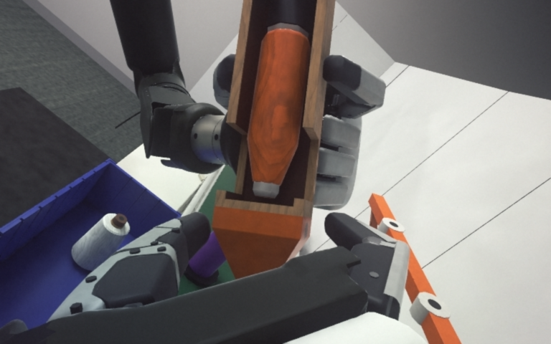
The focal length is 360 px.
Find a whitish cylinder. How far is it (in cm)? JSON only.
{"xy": [100, 249], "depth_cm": 69.3}
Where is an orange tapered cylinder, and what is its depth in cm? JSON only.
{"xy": [290, 70], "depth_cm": 17.8}
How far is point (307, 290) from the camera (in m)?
0.087
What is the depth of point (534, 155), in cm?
70.1
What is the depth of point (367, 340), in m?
0.077
